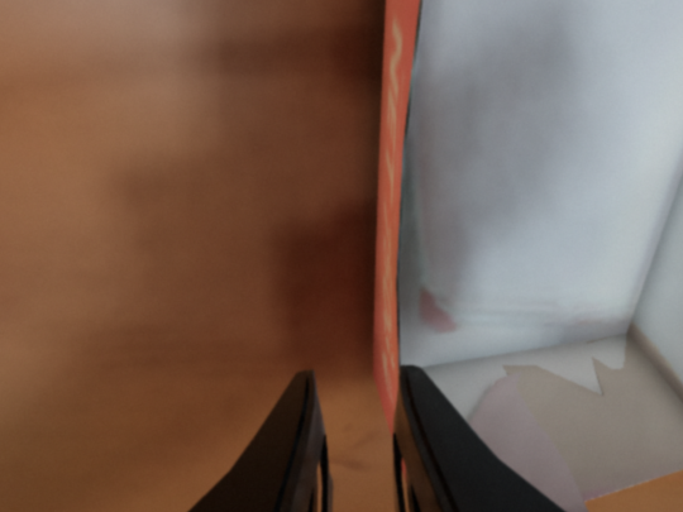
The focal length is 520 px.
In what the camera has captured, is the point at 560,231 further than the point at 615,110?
Yes

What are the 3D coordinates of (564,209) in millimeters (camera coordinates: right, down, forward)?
(77, -16, 176)

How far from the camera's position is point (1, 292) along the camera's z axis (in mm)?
155

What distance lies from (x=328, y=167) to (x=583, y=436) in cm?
12.9

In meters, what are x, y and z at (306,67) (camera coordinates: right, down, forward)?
(-0.009, -0.051, 0.141)

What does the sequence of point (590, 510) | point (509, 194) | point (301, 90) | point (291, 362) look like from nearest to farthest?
1. point (301, 90)
2. point (509, 194)
3. point (291, 362)
4. point (590, 510)

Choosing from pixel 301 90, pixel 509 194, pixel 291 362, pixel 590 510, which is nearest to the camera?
pixel 301 90

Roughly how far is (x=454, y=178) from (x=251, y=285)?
0.073 meters

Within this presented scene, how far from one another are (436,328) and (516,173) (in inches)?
2.50

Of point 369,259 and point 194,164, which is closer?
point 194,164

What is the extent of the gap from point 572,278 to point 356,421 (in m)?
0.102

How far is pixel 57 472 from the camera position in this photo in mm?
193

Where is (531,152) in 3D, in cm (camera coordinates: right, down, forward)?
(6.0, -3.3, 16.2)

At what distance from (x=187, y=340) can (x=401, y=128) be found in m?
0.115

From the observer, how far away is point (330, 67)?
142 millimetres

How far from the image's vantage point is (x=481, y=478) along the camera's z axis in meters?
0.060

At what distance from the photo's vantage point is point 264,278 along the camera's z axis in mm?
171

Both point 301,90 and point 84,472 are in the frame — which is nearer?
point 301,90

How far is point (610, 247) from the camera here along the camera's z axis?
7.43 inches

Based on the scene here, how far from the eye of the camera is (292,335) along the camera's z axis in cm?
18.4

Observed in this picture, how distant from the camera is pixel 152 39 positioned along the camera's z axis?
5.16 inches

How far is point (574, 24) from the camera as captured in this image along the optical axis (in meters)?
0.143

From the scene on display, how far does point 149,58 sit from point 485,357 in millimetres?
156
